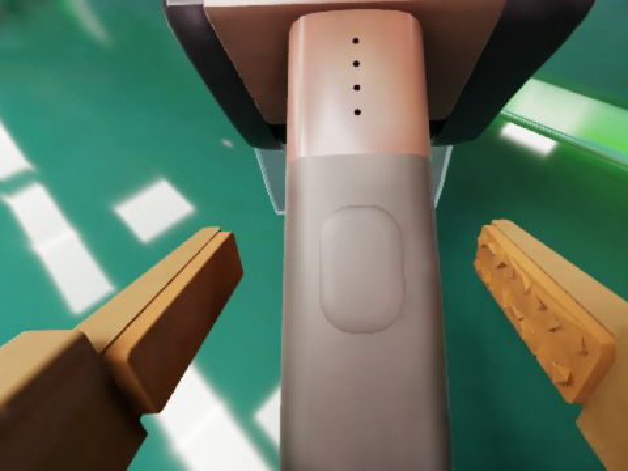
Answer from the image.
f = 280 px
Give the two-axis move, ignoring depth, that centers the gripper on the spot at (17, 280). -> 171 millimetres to the left, 51 millimetres down
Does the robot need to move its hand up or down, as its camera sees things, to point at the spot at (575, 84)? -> Up
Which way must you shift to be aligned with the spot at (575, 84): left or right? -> Right
